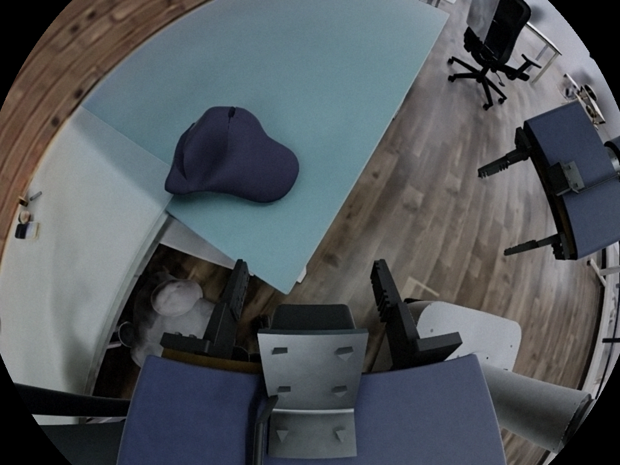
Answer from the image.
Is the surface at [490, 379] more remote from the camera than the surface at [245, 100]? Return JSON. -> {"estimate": true}
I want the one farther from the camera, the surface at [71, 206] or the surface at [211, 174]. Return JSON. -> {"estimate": "surface at [71, 206]"}
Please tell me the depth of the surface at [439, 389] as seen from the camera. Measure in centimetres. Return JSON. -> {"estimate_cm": 6.1}
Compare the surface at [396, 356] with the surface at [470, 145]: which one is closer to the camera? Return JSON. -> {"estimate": "surface at [396, 356]"}
